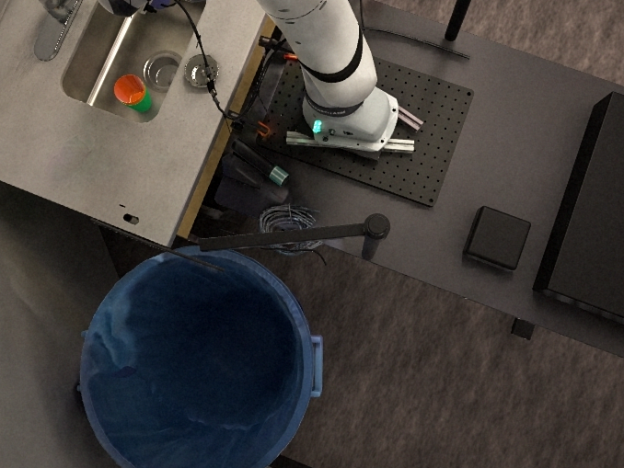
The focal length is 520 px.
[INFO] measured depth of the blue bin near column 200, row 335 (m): 1.9
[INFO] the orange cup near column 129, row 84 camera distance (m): 1.4
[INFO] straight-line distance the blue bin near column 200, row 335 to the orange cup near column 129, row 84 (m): 0.9
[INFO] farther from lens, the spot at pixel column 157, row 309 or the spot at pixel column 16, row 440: spot at pixel column 157, row 309
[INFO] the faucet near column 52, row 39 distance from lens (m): 1.3
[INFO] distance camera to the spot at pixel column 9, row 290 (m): 1.4
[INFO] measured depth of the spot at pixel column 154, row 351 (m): 1.6
